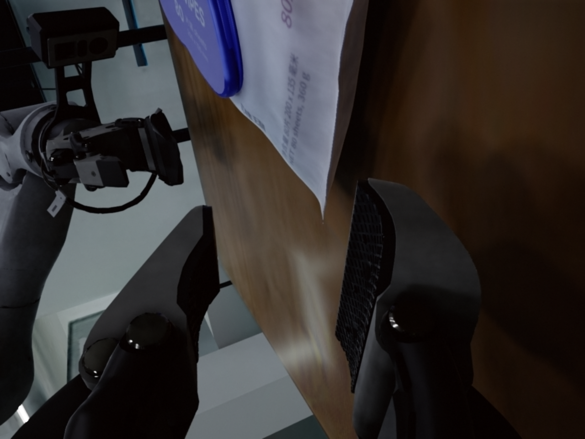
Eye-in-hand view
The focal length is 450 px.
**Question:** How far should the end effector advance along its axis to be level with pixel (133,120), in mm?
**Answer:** 250 millimetres.

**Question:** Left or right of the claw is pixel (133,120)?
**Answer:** Left.

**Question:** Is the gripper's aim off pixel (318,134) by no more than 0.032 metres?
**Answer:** Yes.

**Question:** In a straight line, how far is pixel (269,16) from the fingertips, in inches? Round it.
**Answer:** 3 inches.

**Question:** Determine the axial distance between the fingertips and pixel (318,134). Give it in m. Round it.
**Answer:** 0.06 metres.

